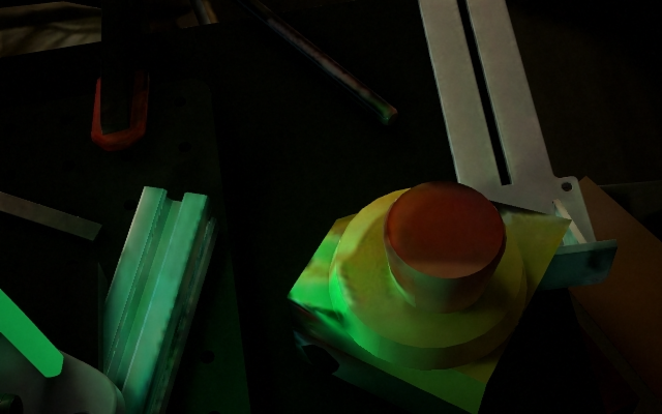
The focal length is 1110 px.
How much distance separates the camera from pixel [197, 198]?
[a] 4 inches
[b] 9 inches
[c] 17 inches
[c]
How far away from the viewer does the pen at [367, 97] sit?
[a] 10 inches
[b] 20 inches
[b]
Which one is more in the foreground, pixel [95, 358] or the metal strip at [59, 220]?
[a] the metal strip at [59, 220]
[b] pixel [95, 358]
[b]
